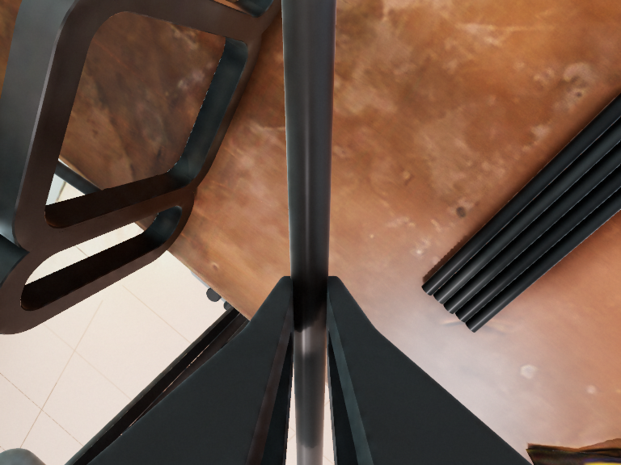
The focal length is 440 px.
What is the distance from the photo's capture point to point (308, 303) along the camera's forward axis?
4.50 inches

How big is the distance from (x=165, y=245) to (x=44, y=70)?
0.237m

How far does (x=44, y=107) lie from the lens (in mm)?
193

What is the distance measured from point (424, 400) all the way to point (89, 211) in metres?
0.271

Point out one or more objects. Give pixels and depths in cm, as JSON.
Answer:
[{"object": "black rod", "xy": [312, 123], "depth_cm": 8.7}]

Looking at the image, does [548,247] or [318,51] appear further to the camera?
[548,247]

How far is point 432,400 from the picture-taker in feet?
0.204

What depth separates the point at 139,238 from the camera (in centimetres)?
39.2

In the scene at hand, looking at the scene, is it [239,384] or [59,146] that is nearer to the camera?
[239,384]

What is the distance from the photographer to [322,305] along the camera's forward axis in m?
0.116

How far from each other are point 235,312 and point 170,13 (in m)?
0.702

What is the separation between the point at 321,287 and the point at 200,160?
0.959ft

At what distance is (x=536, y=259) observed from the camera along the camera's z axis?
328 millimetres

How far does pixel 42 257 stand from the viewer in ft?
0.831

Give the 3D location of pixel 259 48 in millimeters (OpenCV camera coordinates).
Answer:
(-40, -146, 347)

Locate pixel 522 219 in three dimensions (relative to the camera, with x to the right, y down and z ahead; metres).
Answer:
(0.156, -0.009, 0.321)

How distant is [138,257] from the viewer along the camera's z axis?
371 millimetres

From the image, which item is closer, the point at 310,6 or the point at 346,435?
the point at 310,6
